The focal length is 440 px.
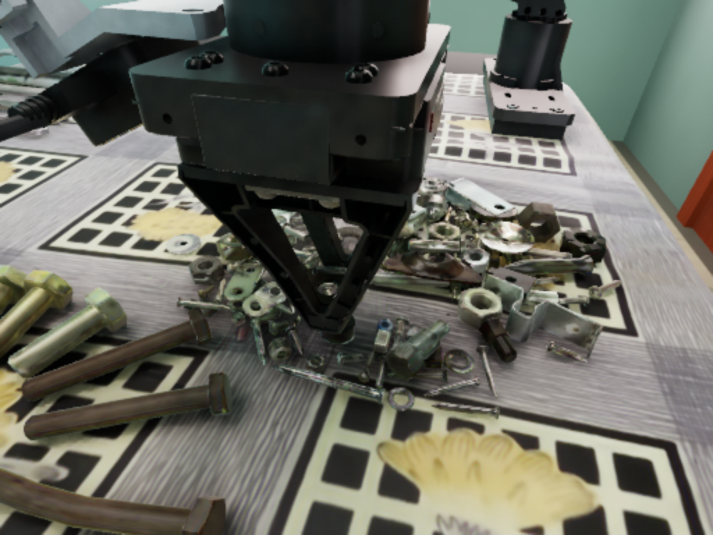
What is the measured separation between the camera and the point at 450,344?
0.204 metres

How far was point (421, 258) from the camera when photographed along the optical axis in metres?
0.232

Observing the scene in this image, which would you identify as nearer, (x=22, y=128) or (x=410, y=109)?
(x=410, y=109)

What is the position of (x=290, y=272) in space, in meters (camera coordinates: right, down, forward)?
(-0.023, 0.002, 0.154)

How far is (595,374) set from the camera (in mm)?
194

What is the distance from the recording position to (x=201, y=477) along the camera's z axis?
152 millimetres

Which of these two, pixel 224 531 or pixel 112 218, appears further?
pixel 112 218

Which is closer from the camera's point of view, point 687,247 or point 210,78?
point 210,78

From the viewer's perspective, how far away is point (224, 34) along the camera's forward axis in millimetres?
1280

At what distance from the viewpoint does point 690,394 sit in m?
0.186

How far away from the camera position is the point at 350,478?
6.04 inches

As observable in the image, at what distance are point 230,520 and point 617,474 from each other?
0.136 meters

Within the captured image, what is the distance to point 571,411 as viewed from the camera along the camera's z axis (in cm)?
17.8

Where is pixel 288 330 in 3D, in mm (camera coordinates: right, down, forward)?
(-31, 29, 201)

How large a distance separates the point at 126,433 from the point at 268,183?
4.58 inches

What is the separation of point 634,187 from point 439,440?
27.7cm

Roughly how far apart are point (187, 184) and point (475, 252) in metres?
0.165
